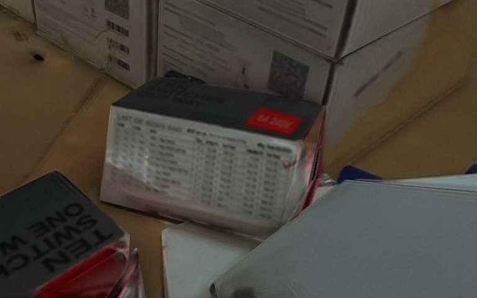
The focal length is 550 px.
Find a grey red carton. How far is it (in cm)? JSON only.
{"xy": [171, 134], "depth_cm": 26.6}
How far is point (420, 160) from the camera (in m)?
0.343
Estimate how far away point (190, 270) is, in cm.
25.3
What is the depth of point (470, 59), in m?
0.455
